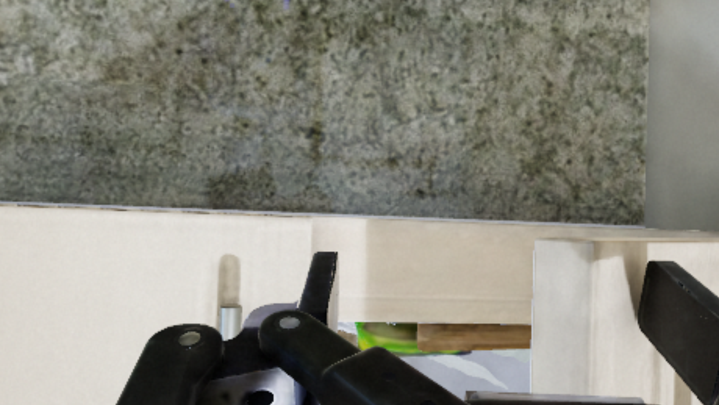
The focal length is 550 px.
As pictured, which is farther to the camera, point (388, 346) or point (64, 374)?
point (388, 346)

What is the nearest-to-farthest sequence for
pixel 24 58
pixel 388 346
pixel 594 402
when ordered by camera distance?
pixel 594 402, pixel 388 346, pixel 24 58

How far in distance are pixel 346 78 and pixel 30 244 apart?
39.6 centimetres

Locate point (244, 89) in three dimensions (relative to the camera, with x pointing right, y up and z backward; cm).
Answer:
(-12.9, 12.7, -61.5)

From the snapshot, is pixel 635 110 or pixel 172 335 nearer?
pixel 172 335

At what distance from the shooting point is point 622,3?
67.1 cm

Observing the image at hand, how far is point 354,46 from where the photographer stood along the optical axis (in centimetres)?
63.0

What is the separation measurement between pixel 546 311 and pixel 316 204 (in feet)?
1.577

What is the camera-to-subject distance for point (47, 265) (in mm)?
315

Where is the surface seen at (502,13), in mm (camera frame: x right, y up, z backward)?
(172, 227, -652)

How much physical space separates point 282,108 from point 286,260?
1.064ft

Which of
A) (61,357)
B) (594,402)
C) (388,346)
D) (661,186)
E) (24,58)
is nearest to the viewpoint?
(594,402)

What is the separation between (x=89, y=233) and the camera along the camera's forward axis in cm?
31.8

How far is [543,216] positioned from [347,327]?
29.4 cm

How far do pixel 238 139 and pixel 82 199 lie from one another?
0.584 ft

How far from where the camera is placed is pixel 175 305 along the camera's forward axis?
12.71 inches

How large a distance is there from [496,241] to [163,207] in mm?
390

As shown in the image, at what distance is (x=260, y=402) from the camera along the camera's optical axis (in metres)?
0.108

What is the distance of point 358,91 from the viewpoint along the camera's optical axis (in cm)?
63.0

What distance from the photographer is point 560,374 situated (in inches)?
5.90

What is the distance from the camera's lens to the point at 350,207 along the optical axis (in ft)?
2.060

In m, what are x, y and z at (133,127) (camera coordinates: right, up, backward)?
(-0.247, 0.082, -0.600)

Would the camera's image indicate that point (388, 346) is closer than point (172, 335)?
No
